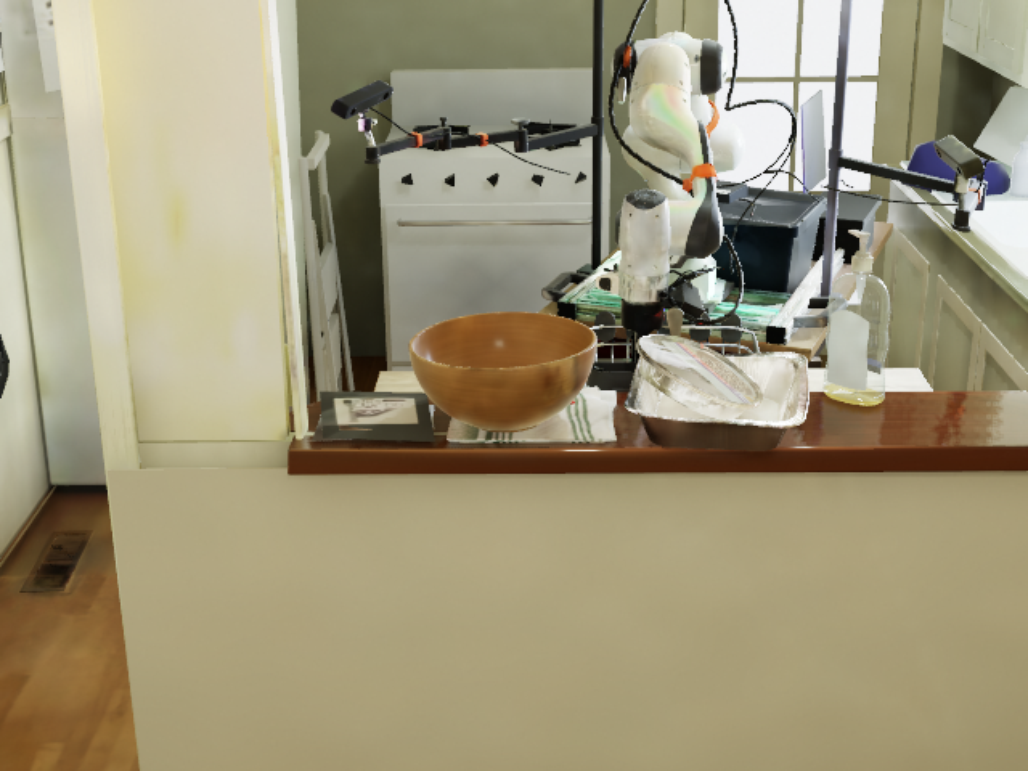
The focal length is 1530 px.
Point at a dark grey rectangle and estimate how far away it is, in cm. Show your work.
Pixel: (403, 413)
Edge pixels: (321, 416), (433, 416)
Apparent size = 433 - 321 = 112 px
Actual size ~ 17.1 cm
Distance = focal length * actual size / apparent size = 1530 * 17.1 / 112 = 233.6 cm
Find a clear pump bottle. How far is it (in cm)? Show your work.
Pixel: (868, 299)
Edge pixels: (853, 404), (860, 271)
Apparent size = sqrt((860 - 853)**2 + (404 - 271)**2) = 133 px
Actual size ~ 20.8 cm
Distance = focal length * actual size / apparent size = 1530 * 20.8 / 133 = 239.3 cm
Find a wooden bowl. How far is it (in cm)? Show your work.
Pixel: (506, 347)
Edge pixels: (414, 371), (590, 371)
Apparent size = 590 - 414 = 176 px
Actual size ~ 25.8 cm
Distance = focal length * actual size / apparent size = 1530 * 25.8 / 176 = 224.3 cm
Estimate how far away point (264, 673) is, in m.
2.406
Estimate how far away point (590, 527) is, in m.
2.315
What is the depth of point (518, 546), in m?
2.327
